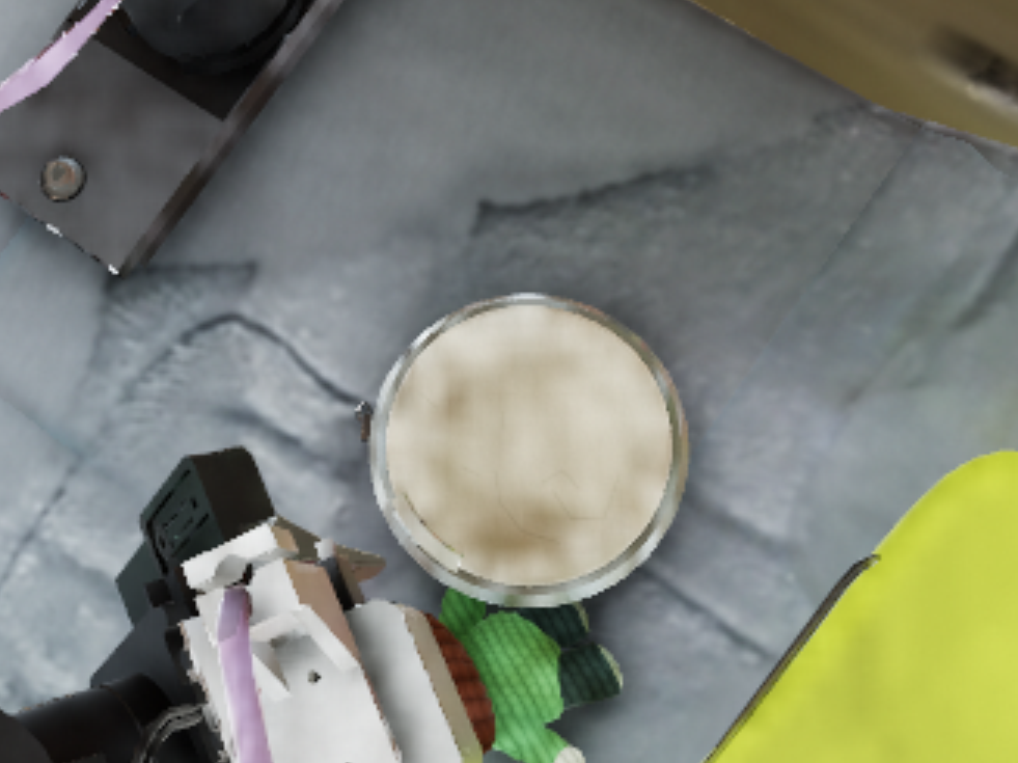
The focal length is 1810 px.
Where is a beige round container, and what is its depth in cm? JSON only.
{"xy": [540, 425], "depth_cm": 57.8}
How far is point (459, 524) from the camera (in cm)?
57.5
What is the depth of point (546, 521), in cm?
57.2
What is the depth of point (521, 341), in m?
0.584
